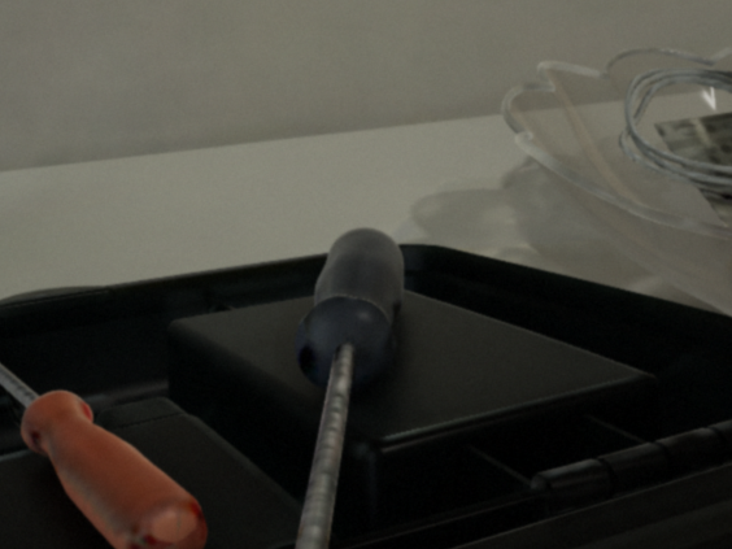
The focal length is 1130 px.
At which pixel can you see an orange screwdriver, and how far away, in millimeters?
(171,534), 148 millimeters

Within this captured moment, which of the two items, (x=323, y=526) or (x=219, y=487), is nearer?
(x=323, y=526)

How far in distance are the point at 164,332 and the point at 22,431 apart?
101mm

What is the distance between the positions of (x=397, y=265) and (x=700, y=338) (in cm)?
6.5

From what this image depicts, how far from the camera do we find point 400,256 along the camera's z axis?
0.260 metres

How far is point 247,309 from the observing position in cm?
27.3

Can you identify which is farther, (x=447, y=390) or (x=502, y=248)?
(x=502, y=248)

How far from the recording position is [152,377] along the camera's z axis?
0.296 metres

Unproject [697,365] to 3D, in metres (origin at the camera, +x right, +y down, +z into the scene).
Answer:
(0.066, 0.018, 0.228)

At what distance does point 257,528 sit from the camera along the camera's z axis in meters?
0.167

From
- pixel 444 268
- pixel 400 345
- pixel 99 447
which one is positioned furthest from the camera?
pixel 444 268

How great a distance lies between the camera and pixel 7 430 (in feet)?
0.876

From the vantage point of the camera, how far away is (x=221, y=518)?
0.563 feet

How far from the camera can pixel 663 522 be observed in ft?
0.434

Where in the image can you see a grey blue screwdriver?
(367, 296)

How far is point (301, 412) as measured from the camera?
0.200 m

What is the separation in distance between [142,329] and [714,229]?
0.524ft

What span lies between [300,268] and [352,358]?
0.129 m

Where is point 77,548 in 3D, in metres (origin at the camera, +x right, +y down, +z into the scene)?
(-0.043, 0.040, 0.165)
